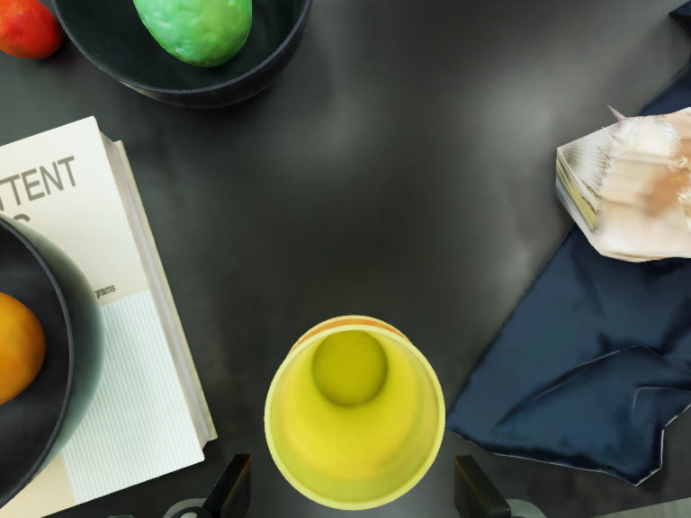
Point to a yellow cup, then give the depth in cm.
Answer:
[336,432], 20.2 cm

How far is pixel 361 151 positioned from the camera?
280mm

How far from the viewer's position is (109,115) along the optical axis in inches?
11.10

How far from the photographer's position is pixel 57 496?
22.7cm

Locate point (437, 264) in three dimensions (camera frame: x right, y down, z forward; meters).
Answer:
(0.072, 0.005, 0.275)

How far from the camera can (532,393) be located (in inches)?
10.25

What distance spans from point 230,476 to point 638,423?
29.7cm

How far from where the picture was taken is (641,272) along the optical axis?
0.857ft

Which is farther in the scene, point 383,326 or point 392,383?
point 392,383

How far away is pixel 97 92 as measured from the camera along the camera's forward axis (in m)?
0.283

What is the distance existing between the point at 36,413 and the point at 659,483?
0.444m

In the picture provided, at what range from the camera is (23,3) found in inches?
9.81

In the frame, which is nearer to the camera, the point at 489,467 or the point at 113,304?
the point at 113,304

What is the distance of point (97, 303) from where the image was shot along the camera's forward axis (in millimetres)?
206

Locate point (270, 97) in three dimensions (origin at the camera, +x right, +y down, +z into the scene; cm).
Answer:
(-6.0, -13.0, 28.3)

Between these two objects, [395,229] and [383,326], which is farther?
[395,229]

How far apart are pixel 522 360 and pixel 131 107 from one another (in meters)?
0.364

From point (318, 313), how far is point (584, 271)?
8.12 inches
